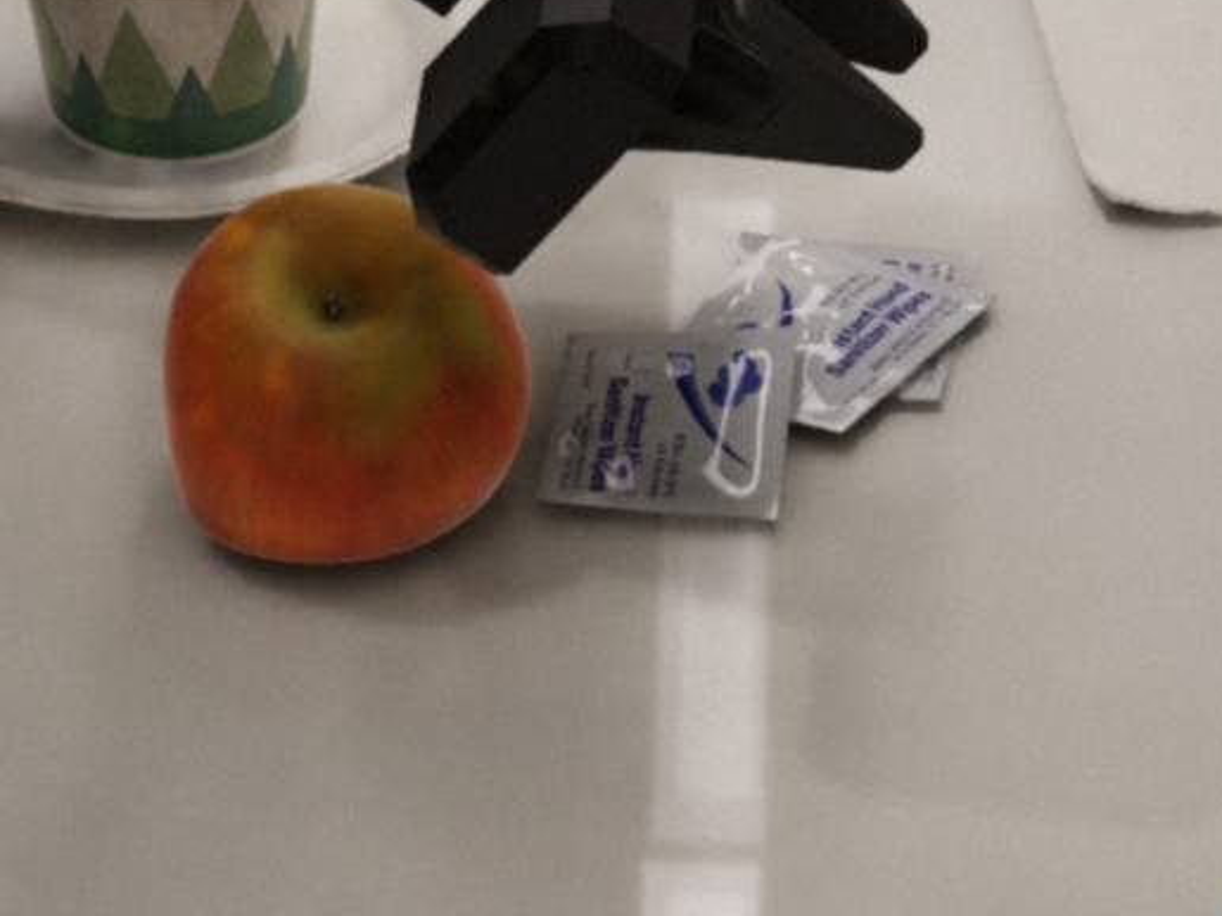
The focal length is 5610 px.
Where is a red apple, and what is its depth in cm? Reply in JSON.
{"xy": [278, 361], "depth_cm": 112.7}
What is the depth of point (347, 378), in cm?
112.6
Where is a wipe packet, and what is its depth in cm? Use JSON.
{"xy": [822, 288], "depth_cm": 122.8}
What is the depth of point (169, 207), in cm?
123.7
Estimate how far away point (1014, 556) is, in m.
1.16
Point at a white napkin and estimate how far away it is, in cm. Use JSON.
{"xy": [1168, 13], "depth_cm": 132.9}
